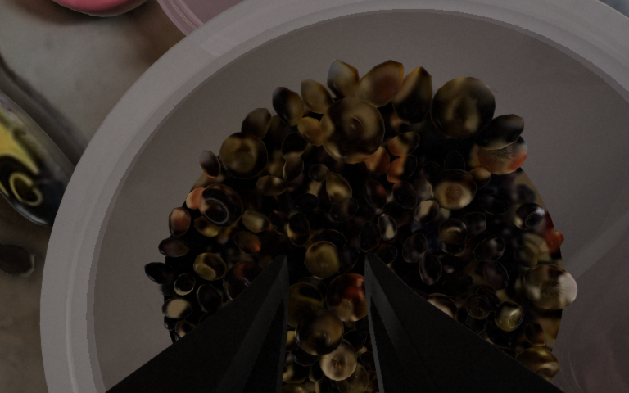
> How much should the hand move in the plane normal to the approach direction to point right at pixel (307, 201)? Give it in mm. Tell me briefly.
Shift 7 mm left and 16 mm up.
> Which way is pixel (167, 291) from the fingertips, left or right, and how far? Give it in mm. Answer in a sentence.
Laterally, pixel (167, 291) lies away from the gripper tips by 66 mm left.
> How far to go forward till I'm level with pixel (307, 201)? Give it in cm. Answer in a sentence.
In the gripper's forward direction, the gap from the tips to pixel (307, 201) measures 1.8 cm.
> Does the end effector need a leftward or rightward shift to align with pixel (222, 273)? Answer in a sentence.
With respect to the fingers, pixel (222, 273) is located on the left.
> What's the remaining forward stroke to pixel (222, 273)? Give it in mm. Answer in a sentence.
Pixel (222, 273) lies ahead of the gripper tips, along the gripper axis, by 6 mm.
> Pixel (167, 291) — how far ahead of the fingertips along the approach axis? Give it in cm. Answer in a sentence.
Looking down the gripper's axis, the fingertips are behind pixel (167, 291) by 1.0 cm.
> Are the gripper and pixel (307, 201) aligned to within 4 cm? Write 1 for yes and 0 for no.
1
